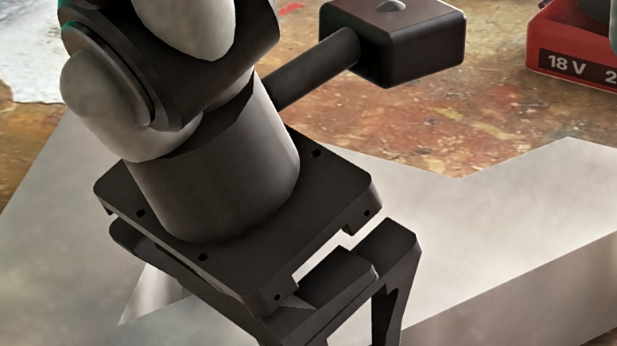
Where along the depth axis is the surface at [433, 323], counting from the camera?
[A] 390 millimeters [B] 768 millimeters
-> [B] 768 millimeters
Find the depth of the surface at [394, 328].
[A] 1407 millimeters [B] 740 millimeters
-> [B] 740 millimeters
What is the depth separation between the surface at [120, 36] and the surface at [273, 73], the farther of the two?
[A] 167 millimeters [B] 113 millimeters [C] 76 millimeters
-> [B] 113 millimeters
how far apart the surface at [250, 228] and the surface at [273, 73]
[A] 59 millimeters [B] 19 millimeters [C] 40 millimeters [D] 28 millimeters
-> [A] 59 millimeters
